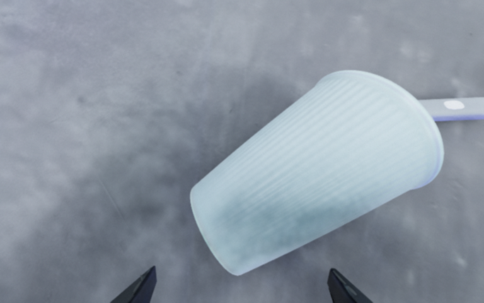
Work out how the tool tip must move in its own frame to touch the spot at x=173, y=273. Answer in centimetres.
4.7 cm left, 2.7 cm down, 2.6 cm forward

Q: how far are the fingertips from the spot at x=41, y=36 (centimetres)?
around 30.9 cm

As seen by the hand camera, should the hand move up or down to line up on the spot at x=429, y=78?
up

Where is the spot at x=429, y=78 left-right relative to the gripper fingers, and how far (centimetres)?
19.2 cm right

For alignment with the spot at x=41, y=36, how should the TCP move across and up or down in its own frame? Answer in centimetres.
22.0 cm left, 16.2 cm up

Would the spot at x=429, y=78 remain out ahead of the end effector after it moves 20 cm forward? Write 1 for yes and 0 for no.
0

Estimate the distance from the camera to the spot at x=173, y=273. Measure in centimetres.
around 12.1 cm

